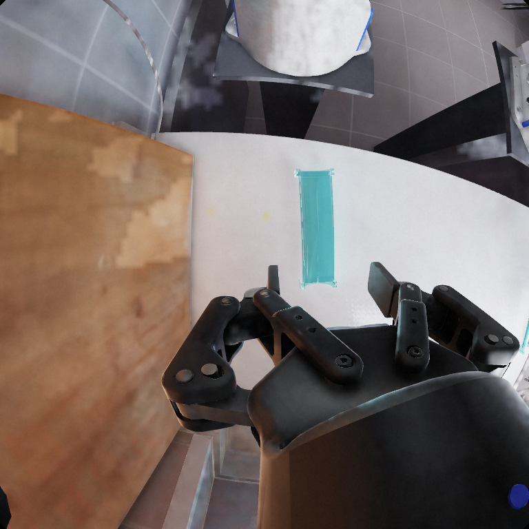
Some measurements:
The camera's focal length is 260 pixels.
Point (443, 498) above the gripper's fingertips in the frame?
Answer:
No.
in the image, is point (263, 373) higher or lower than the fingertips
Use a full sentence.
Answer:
Point (263, 373) is lower in the image.
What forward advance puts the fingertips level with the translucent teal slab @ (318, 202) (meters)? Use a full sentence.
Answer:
The translucent teal slab @ (318, 202) lies ahead of the gripper tips, along the gripper axis, by 0.139 meters.
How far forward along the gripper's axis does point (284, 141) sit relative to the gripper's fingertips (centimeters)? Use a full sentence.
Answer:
The approach depth from the fingertips to point (284, 141) is about 15.7 centimeters.
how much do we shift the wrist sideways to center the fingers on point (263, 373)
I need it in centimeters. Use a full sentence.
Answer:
The left/right gap between the gripper fingers and point (263, 373) measures 4.5 centimeters left.
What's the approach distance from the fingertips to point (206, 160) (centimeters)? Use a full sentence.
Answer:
Along the tool axis, point (206, 160) sits beyond the tool tip by 15.4 centimeters.
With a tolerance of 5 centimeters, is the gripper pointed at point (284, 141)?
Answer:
no
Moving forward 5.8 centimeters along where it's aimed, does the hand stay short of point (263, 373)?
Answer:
yes
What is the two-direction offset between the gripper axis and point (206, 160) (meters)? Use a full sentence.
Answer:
The alignment correction needed for point (206, 160) in the tool frame is 0.115 meters left and 0.077 meters up.
